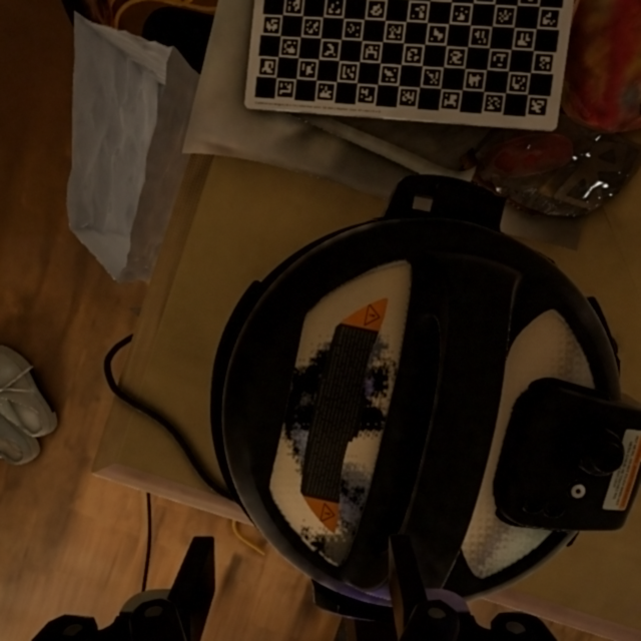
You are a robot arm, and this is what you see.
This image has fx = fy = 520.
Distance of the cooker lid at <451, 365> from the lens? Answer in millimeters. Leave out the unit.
258
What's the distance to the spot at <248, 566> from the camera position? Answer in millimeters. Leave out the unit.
1432
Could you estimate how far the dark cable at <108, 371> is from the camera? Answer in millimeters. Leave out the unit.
577
